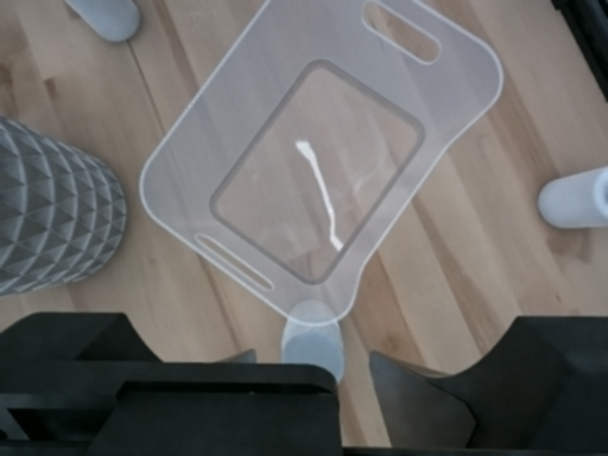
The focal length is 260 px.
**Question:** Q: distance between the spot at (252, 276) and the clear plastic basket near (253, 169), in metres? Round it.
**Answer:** I'd say 0.09 metres.

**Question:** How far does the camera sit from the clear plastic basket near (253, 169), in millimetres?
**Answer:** It's about 227 millimetres away.

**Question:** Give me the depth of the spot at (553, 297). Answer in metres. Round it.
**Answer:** Roughly 0.22 metres from the viewpoint.

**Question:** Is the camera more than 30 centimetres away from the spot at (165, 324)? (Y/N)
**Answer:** N

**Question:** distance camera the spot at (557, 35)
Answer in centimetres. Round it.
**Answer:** I'd estimate 23 centimetres.

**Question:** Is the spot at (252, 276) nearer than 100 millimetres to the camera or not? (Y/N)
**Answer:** N

